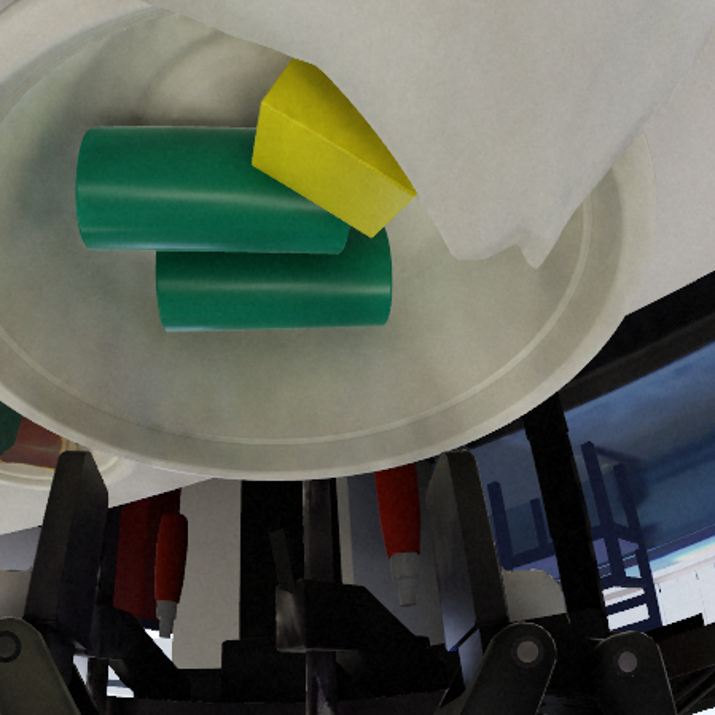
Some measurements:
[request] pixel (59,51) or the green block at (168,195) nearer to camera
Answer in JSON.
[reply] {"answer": "pixel (59,51)"}
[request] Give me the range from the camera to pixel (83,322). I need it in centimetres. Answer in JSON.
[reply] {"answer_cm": 14.7}
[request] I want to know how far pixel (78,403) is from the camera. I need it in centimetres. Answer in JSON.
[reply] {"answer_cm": 14.4}
